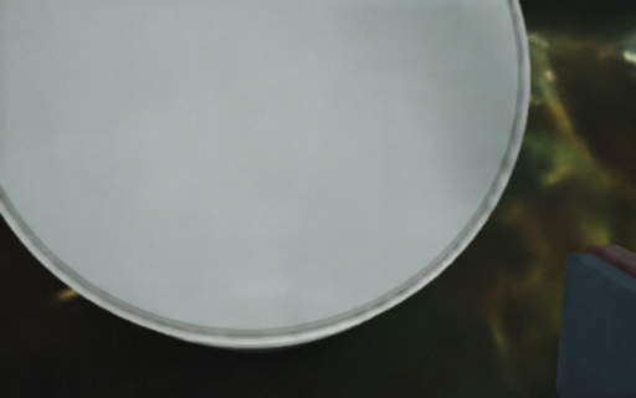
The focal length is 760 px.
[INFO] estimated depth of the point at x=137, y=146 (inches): 3.8
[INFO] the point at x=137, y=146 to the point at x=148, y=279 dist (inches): 0.7
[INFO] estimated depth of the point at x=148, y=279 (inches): 3.7
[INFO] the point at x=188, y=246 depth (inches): 3.7
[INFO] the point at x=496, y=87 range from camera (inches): 4.0
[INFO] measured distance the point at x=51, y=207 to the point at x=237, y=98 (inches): 1.1
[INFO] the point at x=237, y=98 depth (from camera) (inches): 3.9
